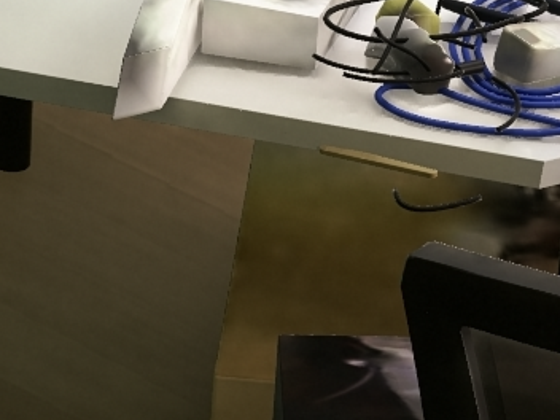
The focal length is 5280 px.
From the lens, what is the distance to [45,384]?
5156mm

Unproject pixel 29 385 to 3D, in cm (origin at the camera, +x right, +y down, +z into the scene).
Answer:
(-24.4, 17.1, 515.2)

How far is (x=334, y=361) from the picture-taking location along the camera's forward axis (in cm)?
415.1

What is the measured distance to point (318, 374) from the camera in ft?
13.56

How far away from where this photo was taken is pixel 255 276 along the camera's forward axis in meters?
4.53

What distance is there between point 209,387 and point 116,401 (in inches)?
3.76

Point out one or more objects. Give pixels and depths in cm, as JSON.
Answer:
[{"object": "blue cable", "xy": [536, 96], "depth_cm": 420.1}]

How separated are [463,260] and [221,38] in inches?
31.82

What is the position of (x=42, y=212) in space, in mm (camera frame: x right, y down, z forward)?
(-245, 2, 5445)

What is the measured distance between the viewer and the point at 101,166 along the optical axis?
18.160 feet

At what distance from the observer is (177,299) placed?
5308mm

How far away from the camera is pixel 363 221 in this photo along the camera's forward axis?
4.62m

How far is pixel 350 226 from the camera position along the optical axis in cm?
461.6

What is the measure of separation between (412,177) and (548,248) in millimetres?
163

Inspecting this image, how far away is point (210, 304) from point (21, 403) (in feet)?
0.89
